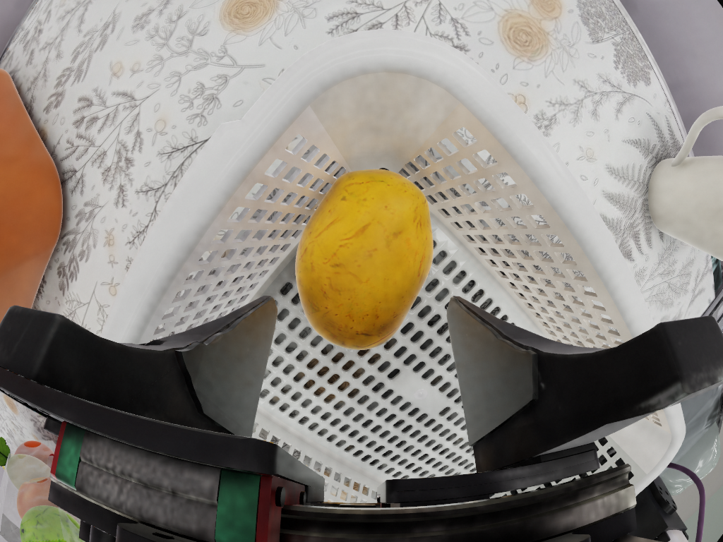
The additional distance from the camera to pixel (314, 272), beyond pixel (250, 413), is 1 in.
Between pixel (348, 461) and pixel (272, 149), the more distant from the lens is pixel (348, 461).
The photo places pixel (129, 400) at a depth of 2 in.
